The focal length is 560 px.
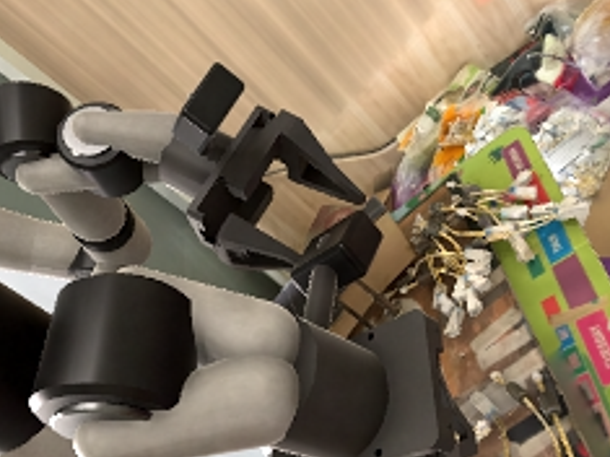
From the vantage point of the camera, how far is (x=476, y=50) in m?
1.289

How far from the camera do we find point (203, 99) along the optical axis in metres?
0.349

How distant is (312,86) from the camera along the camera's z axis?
1.376 metres

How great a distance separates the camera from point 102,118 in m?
0.426

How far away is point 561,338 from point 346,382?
0.300m

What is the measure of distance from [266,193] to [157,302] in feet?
0.842

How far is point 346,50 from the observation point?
1317 millimetres

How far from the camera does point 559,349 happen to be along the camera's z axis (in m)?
0.441

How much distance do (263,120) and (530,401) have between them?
0.291m

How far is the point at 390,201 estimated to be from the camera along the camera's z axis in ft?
4.418

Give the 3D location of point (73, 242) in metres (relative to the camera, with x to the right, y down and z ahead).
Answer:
(-0.277, 0.022, 0.691)

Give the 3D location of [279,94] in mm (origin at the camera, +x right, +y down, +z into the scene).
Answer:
(-58, -303, 1395)

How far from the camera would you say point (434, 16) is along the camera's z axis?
1.257m

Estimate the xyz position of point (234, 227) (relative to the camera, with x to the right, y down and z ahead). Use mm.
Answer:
(-48, 2, 398)

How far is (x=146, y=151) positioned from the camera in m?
0.434
